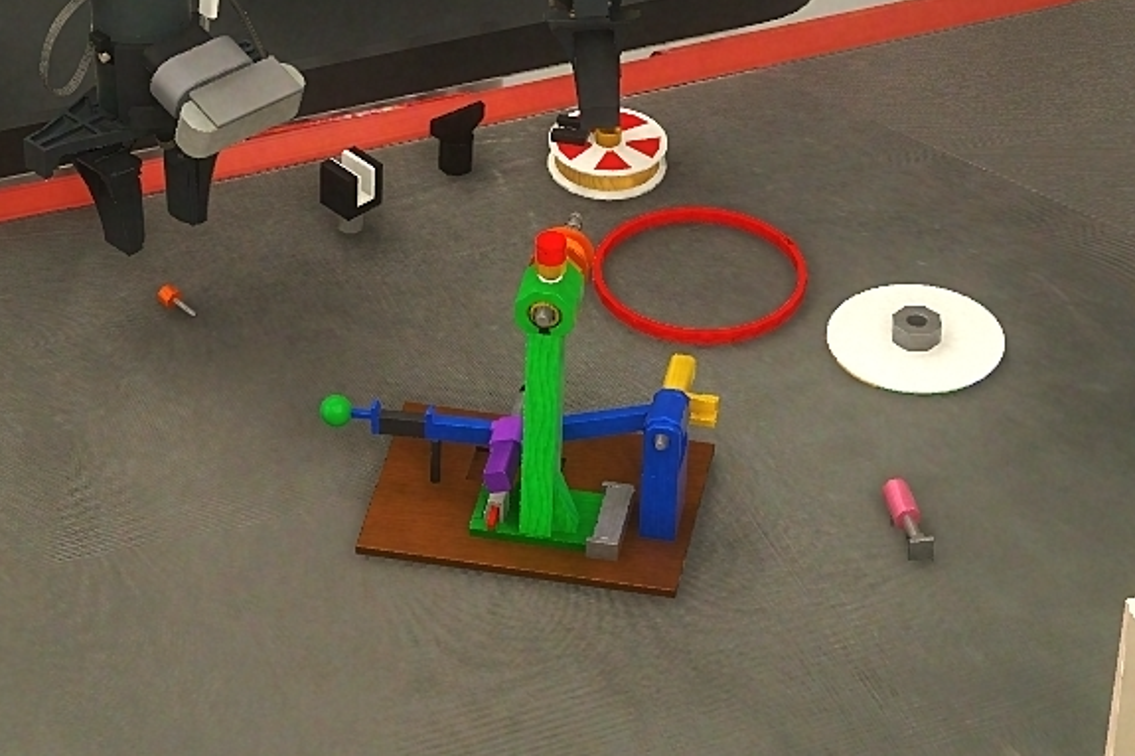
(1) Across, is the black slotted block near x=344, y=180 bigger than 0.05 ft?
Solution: Yes.
